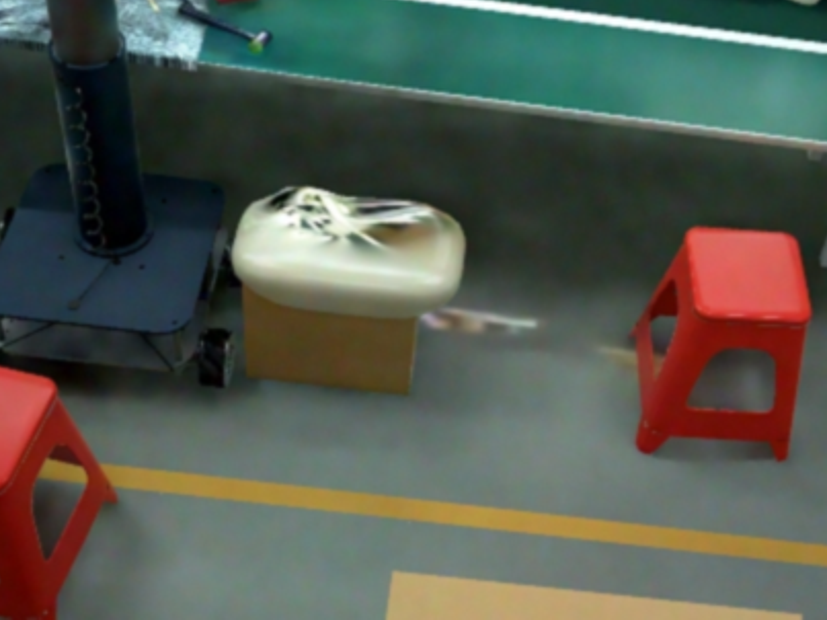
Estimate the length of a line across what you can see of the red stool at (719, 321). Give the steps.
Physical size ≈ 51.5 cm
Opposite edges: (714, 438), (724, 228)
Size in pixels = √((724 − 714)² + (438 − 228)²) = 210 px
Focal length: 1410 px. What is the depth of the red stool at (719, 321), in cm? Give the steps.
Depth = focal length × physical size ÷ size in pixels = 1410 × 51.5 ÷ 210 = 345.8 cm
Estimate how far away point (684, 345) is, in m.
3.248
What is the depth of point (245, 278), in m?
3.175
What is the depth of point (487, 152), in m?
4.121
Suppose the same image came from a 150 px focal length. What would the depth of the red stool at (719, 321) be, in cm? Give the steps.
Depth = focal length × physical size ÷ size in pixels = 150 × 51.5 ÷ 210 = 36.8 cm
